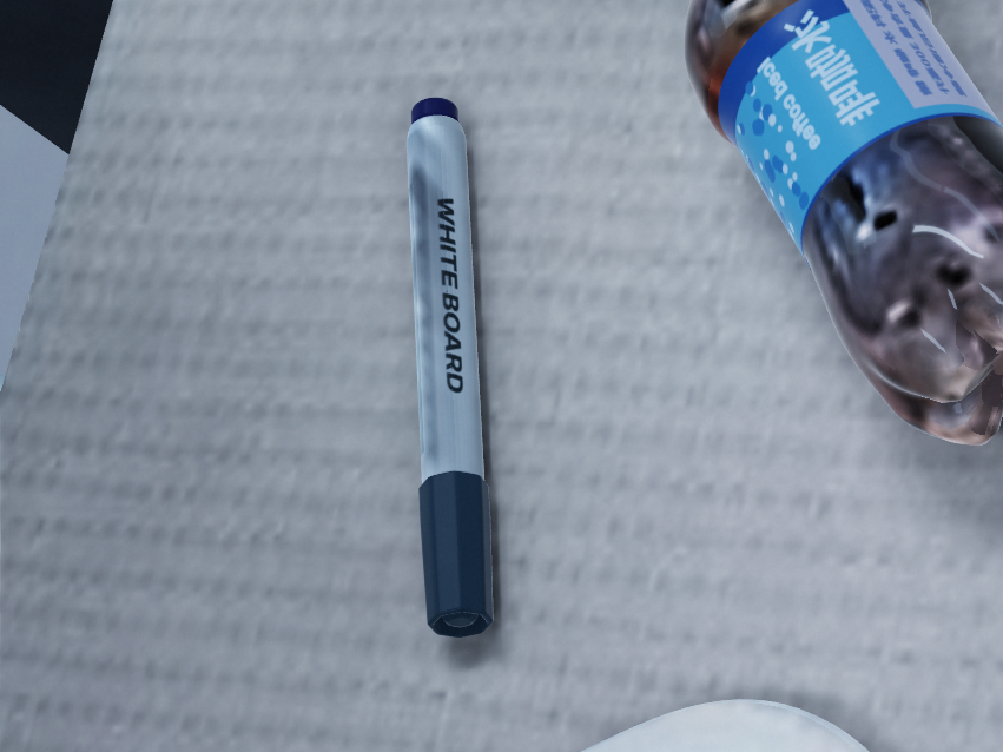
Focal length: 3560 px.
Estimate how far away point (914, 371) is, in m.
0.729
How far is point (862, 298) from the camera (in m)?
0.737
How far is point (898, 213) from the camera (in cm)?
73.6
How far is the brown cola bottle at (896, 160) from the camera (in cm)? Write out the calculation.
Physical span: about 5.1 cm
Edge pixels: (788, 233), (986, 101)
Span in the image = sqrt((986 - 788)^2 + (233 - 101)^2) = 238 px
Depth = focal length * physical span / span in the image = 3560 * 5.1 / 238 = 76.3 cm
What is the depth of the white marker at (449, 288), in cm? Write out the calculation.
Physical span: about 1.4 cm
Edge pixels: (413, 290), (473, 287)
Span in the image = sqrt((473 - 413)^2 + (290 - 287)^2) = 60 px
Depth = focal length * physical span / span in the image = 3560 * 1.4 / 60 = 83.1 cm
